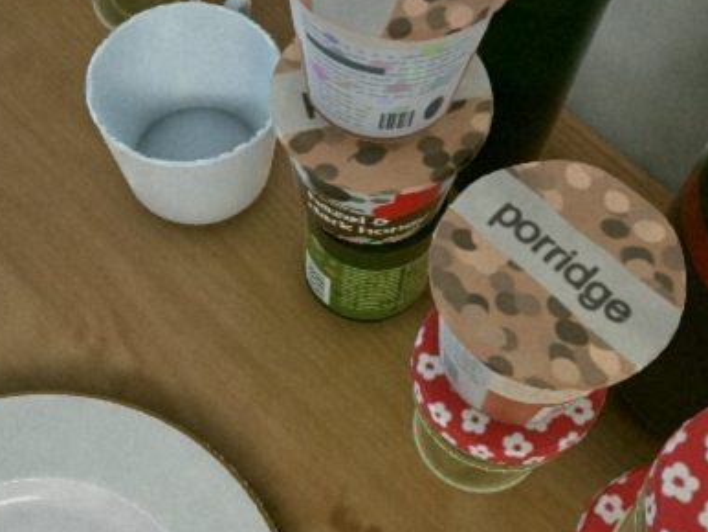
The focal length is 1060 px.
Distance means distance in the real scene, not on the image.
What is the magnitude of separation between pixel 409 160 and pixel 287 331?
15.4 cm

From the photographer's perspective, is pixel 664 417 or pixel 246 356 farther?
pixel 246 356

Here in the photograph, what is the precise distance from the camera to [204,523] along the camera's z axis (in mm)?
482

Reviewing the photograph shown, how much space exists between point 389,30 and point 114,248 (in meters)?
0.265

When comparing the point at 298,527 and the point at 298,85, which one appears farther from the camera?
the point at 298,527

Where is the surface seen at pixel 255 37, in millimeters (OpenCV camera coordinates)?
(-50, -116, 540)

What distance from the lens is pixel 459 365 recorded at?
0.404 metres

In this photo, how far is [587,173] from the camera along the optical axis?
1.292 feet

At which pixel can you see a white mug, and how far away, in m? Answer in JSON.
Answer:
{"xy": [153, 68], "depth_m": 0.566}

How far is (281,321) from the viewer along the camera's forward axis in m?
0.549

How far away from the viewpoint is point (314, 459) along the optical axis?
51.7 cm

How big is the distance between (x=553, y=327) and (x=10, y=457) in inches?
10.69

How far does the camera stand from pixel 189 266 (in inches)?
22.09

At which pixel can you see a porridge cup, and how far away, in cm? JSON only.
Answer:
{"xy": [393, 180], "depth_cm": 42.1}

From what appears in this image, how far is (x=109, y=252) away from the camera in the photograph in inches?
22.15

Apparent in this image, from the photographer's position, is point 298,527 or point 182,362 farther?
point 182,362

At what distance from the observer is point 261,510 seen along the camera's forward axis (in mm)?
482

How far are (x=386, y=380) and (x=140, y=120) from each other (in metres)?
0.198

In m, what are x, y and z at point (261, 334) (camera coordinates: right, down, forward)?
(-0.048, 0.036, 0.546)
